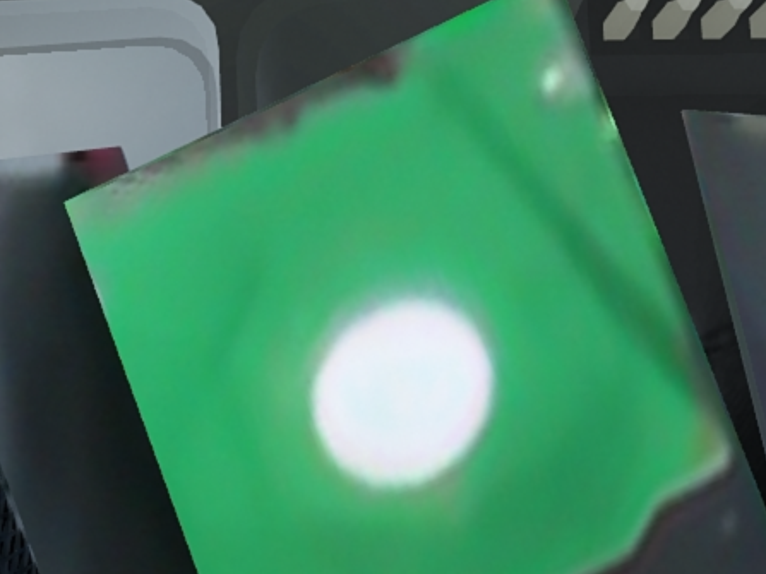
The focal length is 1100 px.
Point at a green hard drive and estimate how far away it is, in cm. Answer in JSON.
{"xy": [352, 487], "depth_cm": 13.4}
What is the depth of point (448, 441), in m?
0.135
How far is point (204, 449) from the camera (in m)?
0.133
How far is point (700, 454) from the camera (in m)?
0.138
